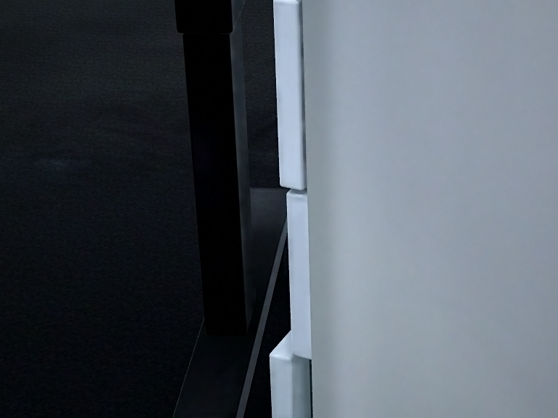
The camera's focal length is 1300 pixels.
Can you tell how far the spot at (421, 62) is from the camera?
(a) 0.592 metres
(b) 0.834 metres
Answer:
(b) 0.834 metres
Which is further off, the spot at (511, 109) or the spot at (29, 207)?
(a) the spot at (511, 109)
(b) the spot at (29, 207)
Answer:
(b) the spot at (29, 207)
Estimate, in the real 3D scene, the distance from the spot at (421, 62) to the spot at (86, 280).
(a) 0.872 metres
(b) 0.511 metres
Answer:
(a) 0.872 metres
